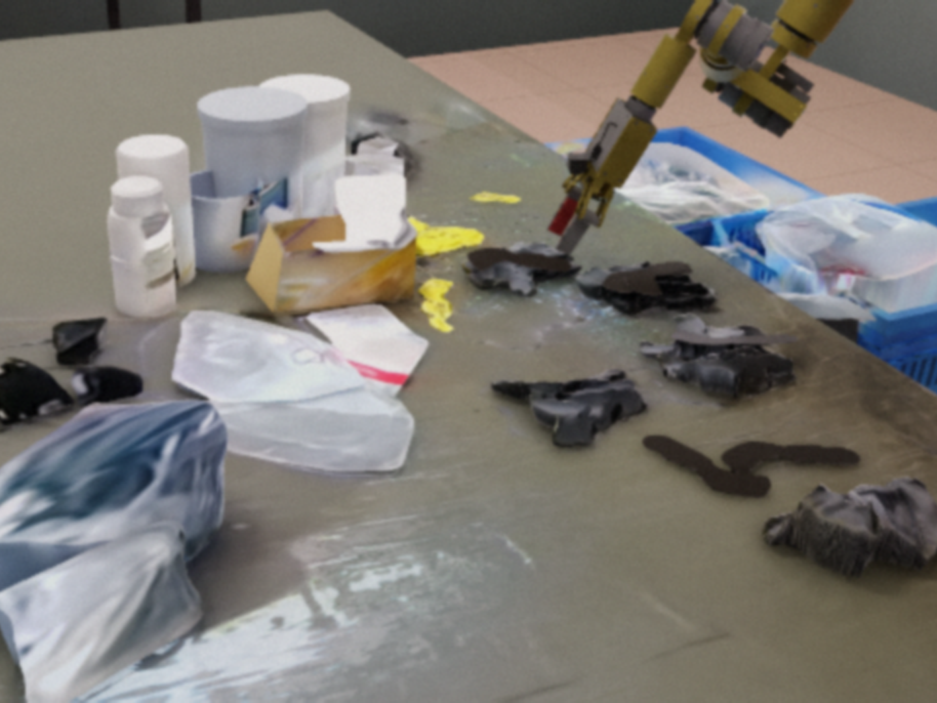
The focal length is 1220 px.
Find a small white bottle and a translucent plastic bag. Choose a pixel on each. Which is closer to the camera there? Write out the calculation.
Small white bottle: pixel (137, 227), depth ≈ 155.7 cm
Translucent plastic bag: pixel (330, 420), depth ≈ 141.0 cm
Depths: 141.0 < 155.7
Closer to the camera: translucent plastic bag
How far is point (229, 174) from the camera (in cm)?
176.4
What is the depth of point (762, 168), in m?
2.678
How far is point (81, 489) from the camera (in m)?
1.113
